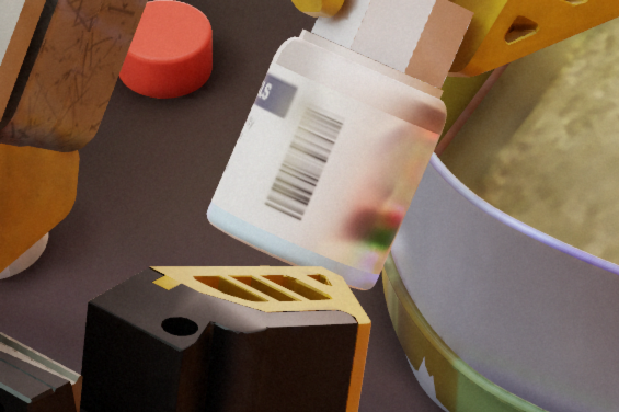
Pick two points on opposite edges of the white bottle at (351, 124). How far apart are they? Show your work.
Physical size ≈ 3.5 cm
Edges: (262, 85), (430, 159)
Size in pixels = √((430 − 262)² + (159 − 85)²) = 184 px
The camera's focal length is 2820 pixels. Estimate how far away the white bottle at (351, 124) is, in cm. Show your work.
Depth = focal length × physical size ÷ size in pixels = 2820 × 3.5 ÷ 184 = 53.6 cm
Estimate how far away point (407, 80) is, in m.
0.536
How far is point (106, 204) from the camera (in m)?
0.772
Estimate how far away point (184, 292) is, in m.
0.456
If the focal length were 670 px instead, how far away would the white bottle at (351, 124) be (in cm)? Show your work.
Depth = focal length × physical size ÷ size in pixels = 670 × 3.5 ÷ 184 = 12.7 cm
